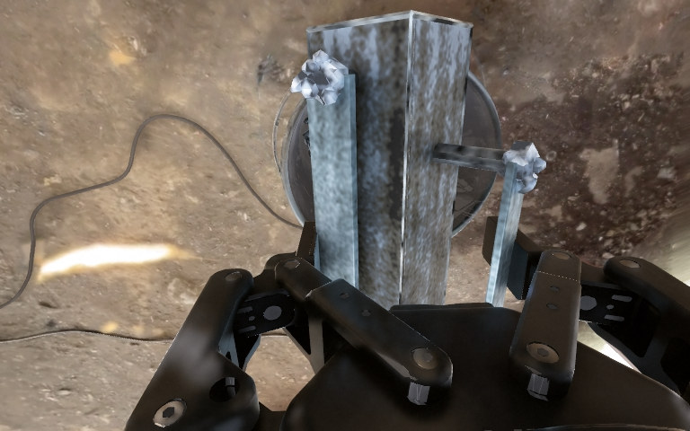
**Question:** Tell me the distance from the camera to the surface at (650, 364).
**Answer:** approximately 9.7 centimetres

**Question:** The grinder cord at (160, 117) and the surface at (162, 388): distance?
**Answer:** approximately 70.6 centimetres

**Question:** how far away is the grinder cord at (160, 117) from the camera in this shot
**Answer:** approximately 65.5 centimetres

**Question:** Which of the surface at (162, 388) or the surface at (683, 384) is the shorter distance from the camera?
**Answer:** the surface at (162, 388)

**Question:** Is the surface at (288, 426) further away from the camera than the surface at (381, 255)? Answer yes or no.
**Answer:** no

